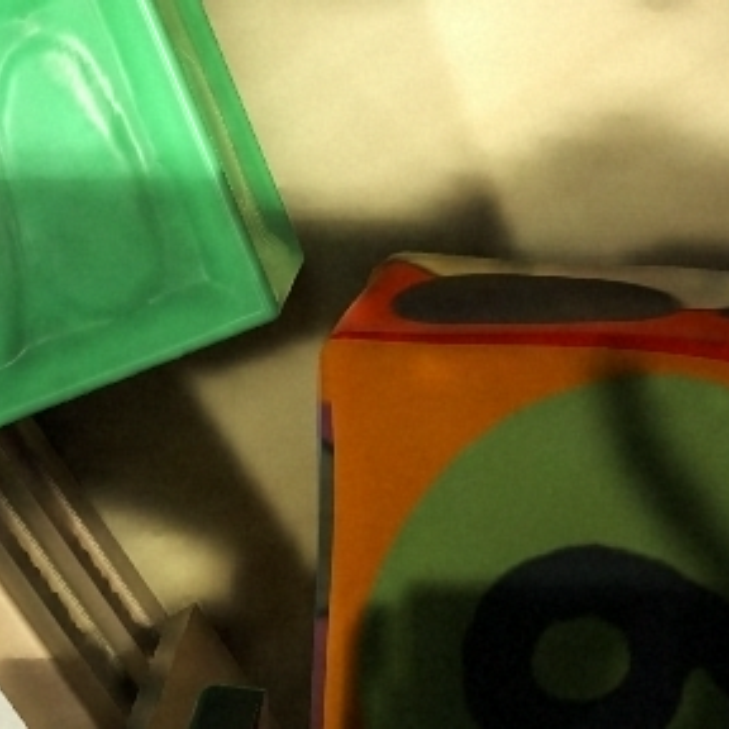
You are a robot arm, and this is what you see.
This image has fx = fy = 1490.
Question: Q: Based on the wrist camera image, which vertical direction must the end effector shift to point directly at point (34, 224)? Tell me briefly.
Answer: Up from the camera's view.

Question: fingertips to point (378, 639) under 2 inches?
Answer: yes

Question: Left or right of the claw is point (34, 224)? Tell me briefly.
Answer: The answer is left.

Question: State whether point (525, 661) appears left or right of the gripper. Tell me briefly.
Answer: For point (525, 661), it's left.

